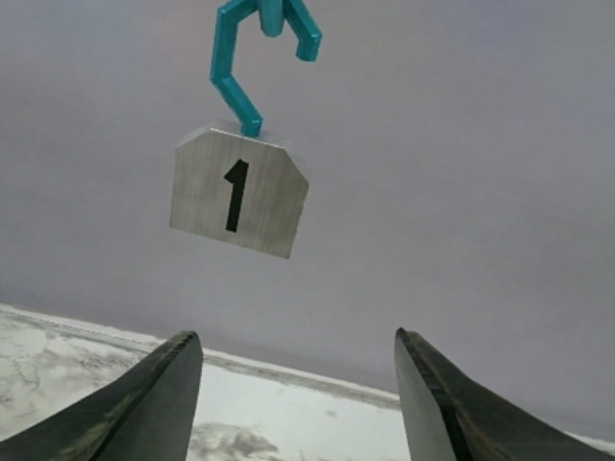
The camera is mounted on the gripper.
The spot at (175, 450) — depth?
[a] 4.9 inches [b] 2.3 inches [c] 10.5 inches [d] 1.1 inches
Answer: a
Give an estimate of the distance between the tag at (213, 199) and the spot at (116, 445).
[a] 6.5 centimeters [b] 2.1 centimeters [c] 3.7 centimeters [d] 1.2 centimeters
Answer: a
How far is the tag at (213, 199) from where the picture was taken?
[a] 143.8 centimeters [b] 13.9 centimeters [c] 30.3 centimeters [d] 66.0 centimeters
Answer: b
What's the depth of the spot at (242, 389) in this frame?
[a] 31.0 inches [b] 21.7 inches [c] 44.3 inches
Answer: b
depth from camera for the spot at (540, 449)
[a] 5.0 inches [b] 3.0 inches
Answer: b
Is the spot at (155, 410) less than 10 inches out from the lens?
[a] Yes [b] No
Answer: a
